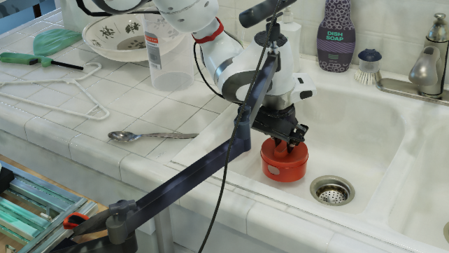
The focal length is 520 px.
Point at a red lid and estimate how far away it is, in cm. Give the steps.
Location: (296, 171)
Opposite edges: (261, 157), (306, 164)
Apparent size = √((306 - 261)² + (164 - 157)²) = 46 px
Actual size ≈ 11.5 cm
Distance = focal length · actual size / apparent size = 520 · 11.5 / 46 = 130.0 cm
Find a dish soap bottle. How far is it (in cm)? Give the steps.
Location: (334, 38)
Opposite edges: (316, 33), (355, 33)
Apparent size = 355 - 316 = 39 px
Actual size ≈ 10.1 cm
Distance = focal length · actual size / apparent size = 520 · 10.1 / 39 = 134.7 cm
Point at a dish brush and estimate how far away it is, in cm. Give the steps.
Location: (366, 69)
Opposite edges: (367, 84), (368, 61)
Apparent size = √((368 - 367)² + (84 - 61)²) = 23 px
Actual size ≈ 6.1 cm
Distance = focal length · actual size / apparent size = 520 · 6.1 / 23 = 137.9 cm
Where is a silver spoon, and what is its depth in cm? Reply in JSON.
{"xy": [112, 134], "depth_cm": 118.5}
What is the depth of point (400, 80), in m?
1.324
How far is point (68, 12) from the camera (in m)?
1.753
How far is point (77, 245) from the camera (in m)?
0.659
